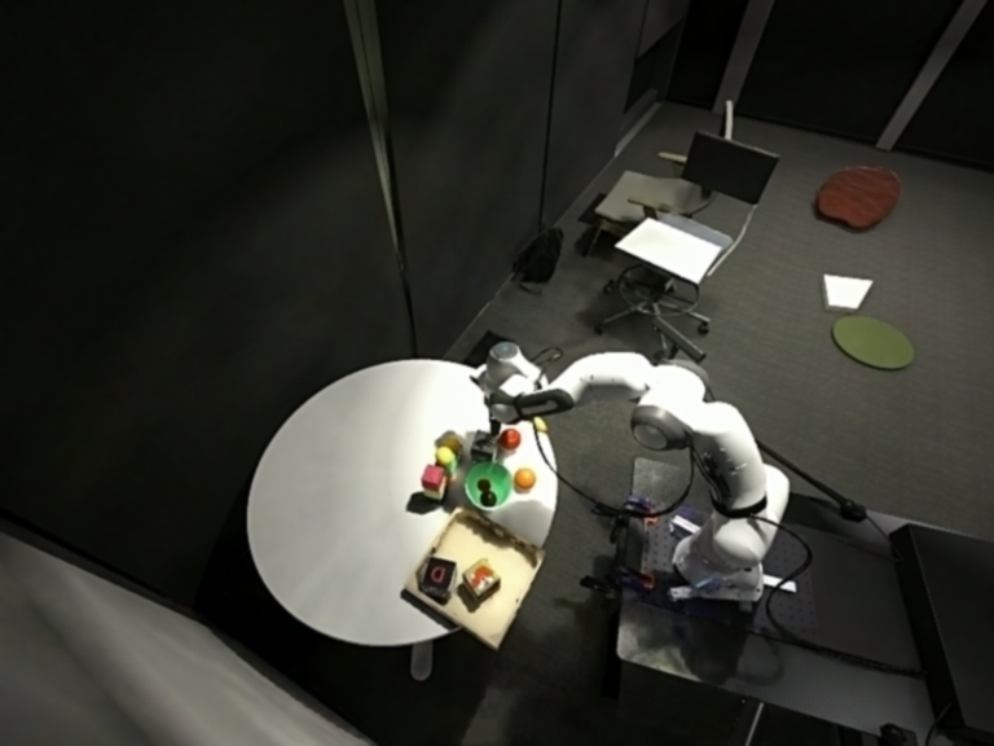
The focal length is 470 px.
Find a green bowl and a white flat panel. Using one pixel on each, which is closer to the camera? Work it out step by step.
Green bowl: pixel (505, 485), depth ≈ 152.2 cm
White flat panel: pixel (667, 241), depth ≈ 266.2 cm
Comparison: 152.2 < 266.2
Answer: green bowl
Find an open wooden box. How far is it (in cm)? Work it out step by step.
Position in the image: (517, 564)
Edges: (433, 541), (522, 602)
Size in the image = √((522 − 433)² + (602 − 541)²) = 108 px
Physical size ≈ 30.3 cm
Depth = focal length × physical size ÷ size in the image = 470 × 30.3 ÷ 108 = 131.9 cm
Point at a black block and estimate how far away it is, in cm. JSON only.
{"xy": [441, 584], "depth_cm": 127.0}
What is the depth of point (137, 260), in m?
1.163
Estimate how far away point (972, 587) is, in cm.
122.2
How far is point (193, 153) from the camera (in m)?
1.170
